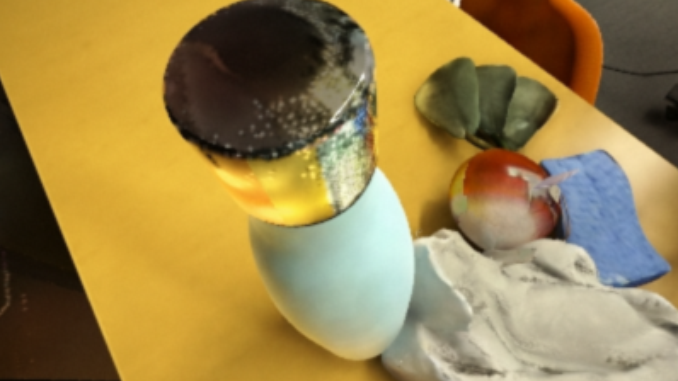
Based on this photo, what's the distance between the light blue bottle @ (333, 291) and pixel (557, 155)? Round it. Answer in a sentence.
That's roughly 12in.
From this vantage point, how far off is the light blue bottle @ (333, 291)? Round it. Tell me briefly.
Roughly 5in from the viewpoint.
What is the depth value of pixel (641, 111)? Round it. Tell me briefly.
47in or so.
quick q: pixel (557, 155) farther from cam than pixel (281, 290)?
yes
